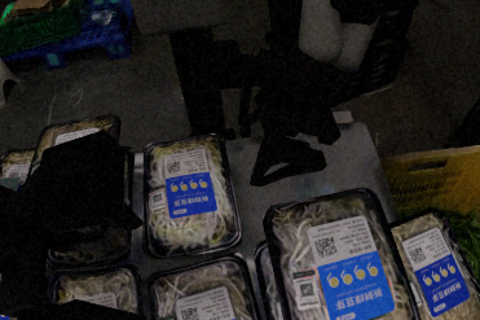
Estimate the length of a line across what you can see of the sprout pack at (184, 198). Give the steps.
Actual size ~ 12.4 cm
Edge pixels: (142, 205), (235, 191)
Size in pixels = sqrt((235 - 142)**2 + (205 - 191)**2) = 94 px
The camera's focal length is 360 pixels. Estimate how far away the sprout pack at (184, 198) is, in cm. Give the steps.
Distance from the camera = focal length * actual size / size in pixels = 360 * 12.4 / 94 = 47.5 cm
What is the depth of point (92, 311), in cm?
18.5
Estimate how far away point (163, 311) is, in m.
0.356
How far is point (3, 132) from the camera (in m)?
1.816
